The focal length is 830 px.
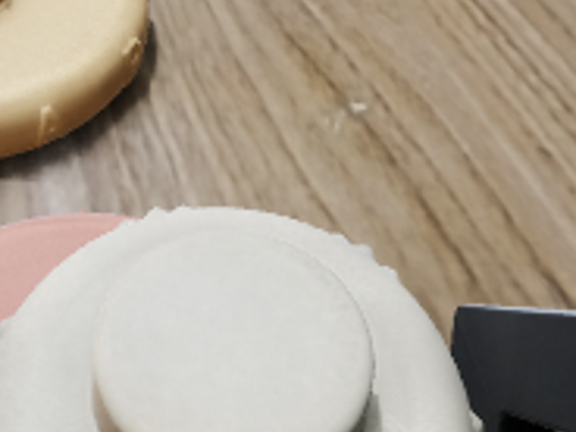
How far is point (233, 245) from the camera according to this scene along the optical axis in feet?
0.27

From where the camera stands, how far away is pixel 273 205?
7.30 inches

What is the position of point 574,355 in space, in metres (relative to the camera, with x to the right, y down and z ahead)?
(0.022, 0.011, 0.071)

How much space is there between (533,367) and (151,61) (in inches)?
6.05

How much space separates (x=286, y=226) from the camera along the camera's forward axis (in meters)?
0.10

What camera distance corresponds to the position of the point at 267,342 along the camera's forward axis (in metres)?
0.08

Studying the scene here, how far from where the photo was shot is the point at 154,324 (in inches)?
2.96

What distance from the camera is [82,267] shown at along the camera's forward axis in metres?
0.09

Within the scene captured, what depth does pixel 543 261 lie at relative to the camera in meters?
0.18

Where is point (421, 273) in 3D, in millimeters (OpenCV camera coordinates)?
(27, 12, 179)

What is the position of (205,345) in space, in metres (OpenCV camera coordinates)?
(-0.008, 0.012, 0.075)

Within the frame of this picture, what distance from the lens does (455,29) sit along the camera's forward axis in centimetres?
23.0

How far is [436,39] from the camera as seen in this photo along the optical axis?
22.7cm
